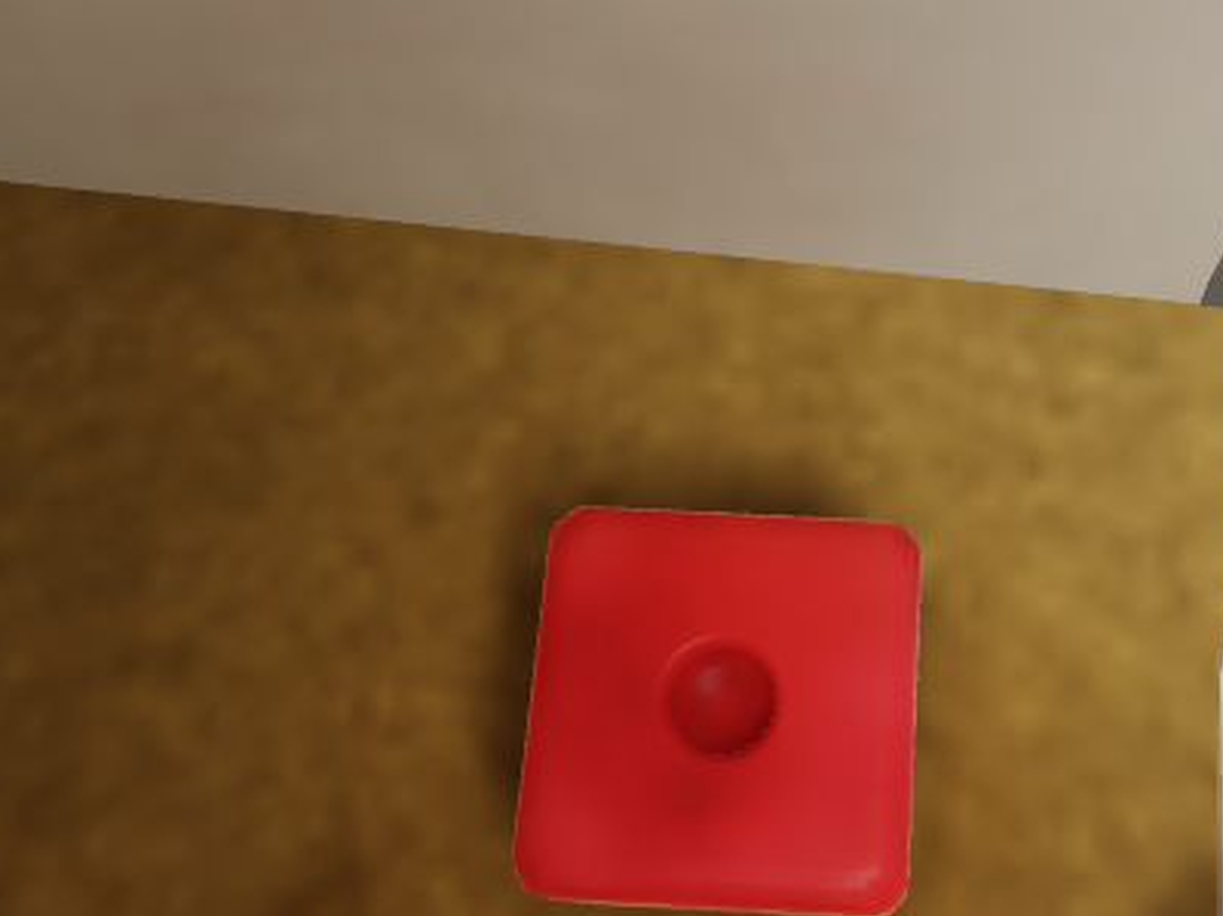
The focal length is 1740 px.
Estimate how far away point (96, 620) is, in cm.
18.5
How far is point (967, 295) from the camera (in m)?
0.198
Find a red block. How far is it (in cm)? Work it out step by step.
Pixel: (706, 773)
Edge pixels: (708, 909), (729, 514)
Size in the image = √((729 − 708)² + (909 − 514)²) = 396 px
Actual size ≈ 3.3 cm
Distance from the camera = focal length × actual size / size in the image = 1740 × 3.3 / 396 = 14.5 cm
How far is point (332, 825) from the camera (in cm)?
17.7
